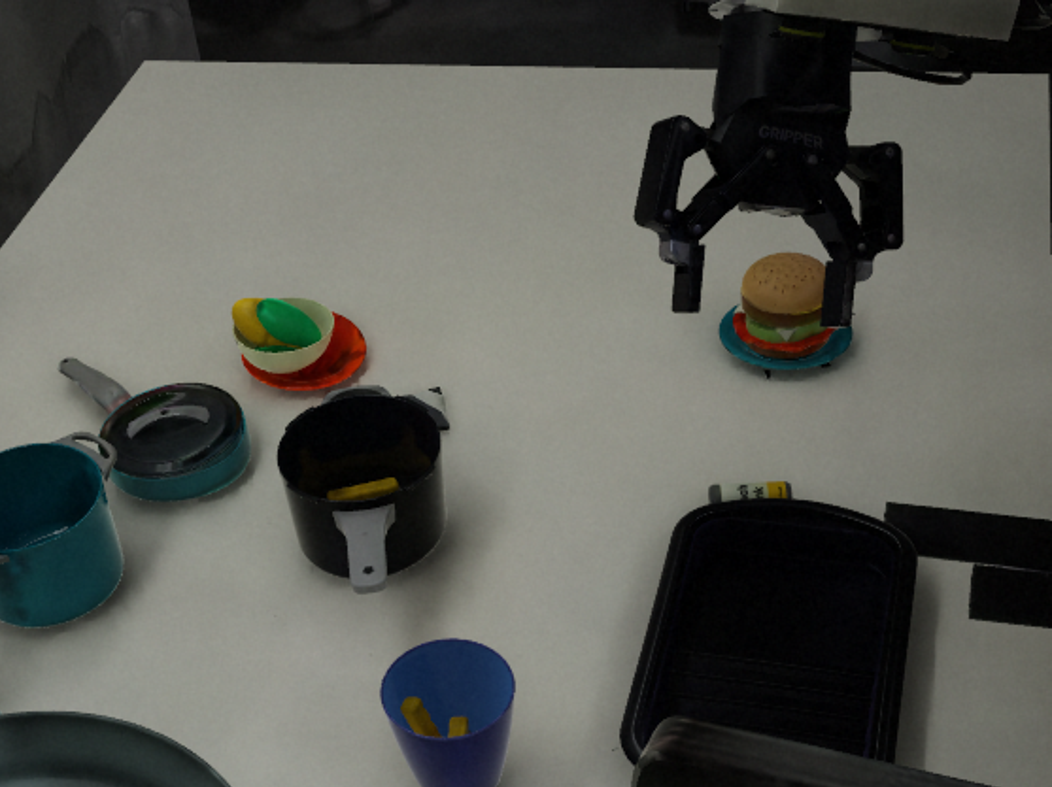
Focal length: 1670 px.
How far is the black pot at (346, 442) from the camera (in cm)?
113.4
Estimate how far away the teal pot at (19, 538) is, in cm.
122.3
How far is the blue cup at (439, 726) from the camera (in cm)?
101.5
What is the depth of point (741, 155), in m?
0.902
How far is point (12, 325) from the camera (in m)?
1.462
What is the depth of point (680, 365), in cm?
128.6
